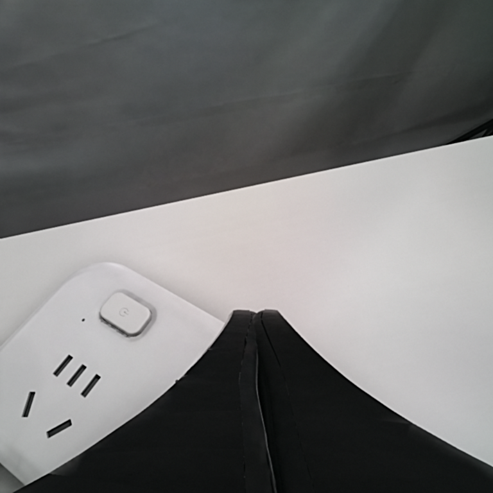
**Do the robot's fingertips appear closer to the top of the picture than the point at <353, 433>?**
Yes.

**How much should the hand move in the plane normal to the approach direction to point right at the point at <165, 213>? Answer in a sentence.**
Before approaching the point at <165, 213>, the arm must first move 45 mm to the left and 12 mm up.

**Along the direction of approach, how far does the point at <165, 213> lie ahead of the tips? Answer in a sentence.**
In the gripper's forward direction, the gap from the tips to the point at <165, 213> measures 114 mm.

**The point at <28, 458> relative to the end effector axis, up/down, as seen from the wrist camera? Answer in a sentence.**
The up/down offset of the point at <28, 458> from the tool axis, in the gripper's frame, is 44 mm down.

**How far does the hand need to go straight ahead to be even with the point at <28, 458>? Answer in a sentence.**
The forward offset of the point at <28, 458> from the gripper's fingertips along the approach axis is 13 mm.

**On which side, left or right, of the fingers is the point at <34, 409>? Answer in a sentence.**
Compared with the jaws, the point at <34, 409> is off to the left.

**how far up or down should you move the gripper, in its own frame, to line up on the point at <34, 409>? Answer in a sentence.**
In tool coordinates, the vertical delta from the gripper's pointing axis to the point at <34, 409> is 35 mm down.

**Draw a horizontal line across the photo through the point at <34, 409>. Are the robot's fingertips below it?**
No.

